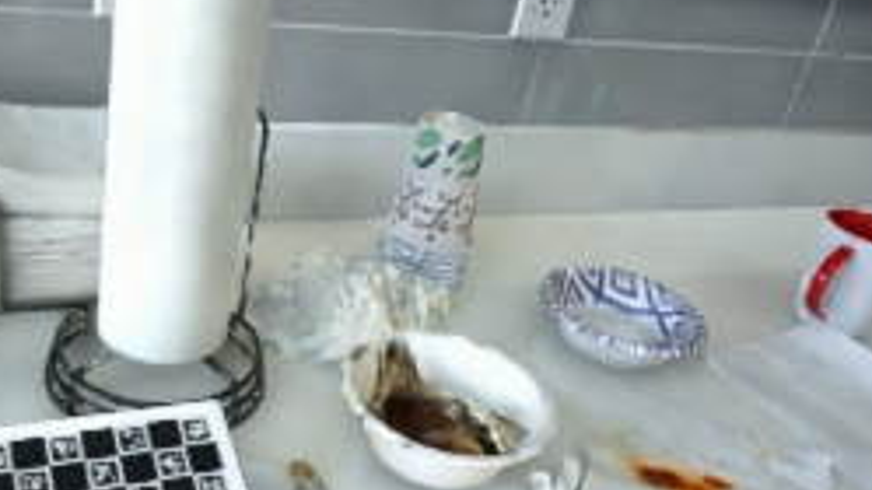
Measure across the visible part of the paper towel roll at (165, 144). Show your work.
Actual size: about 9.2 cm
Edges: (108, 137), (251, 156)
Size in pixels = sqrt((251 - 108)^2 + (156 - 137)^2) = 144 px
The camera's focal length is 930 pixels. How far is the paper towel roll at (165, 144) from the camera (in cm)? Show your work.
Distance = focal length * actual size / size in pixels = 930 * 9.2 / 144 = 59.4 cm
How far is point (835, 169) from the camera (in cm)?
126.4
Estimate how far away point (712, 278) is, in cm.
103.4
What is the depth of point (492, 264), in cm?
98.1
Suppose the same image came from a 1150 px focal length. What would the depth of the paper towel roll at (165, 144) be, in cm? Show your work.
Distance = focal length * actual size / size in pixels = 1150 * 9.2 / 144 = 73.5 cm
